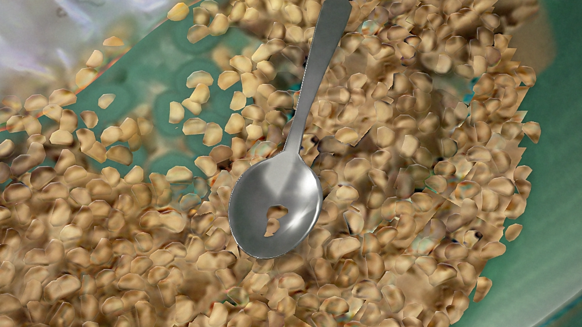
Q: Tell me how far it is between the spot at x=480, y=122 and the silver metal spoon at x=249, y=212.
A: It comes to 10.7 cm.
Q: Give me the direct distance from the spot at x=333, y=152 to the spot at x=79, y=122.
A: About 10.9 cm.
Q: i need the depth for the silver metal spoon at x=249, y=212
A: 62.7 cm from the camera.
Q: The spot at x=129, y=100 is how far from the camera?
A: The camera is 66.6 cm from the spot at x=129, y=100.
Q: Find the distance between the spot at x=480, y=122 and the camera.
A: 65.5 cm.
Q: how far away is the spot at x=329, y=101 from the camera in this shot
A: It's roughly 67.0 cm from the lens.
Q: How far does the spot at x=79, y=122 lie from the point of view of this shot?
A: I'd say 66.0 cm.
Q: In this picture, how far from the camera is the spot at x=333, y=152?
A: Depth: 65.2 cm.
